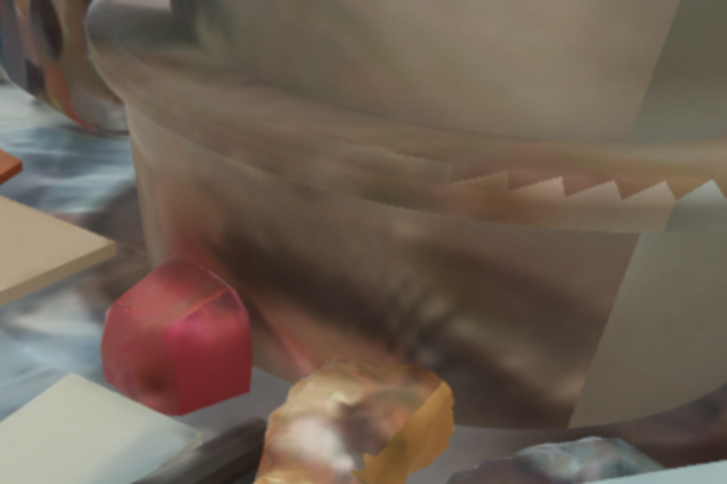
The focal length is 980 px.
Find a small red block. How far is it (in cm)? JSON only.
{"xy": [199, 332], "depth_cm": 25.9}
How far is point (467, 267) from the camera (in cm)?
23.1
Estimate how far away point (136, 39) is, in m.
0.269
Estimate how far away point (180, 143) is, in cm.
25.6
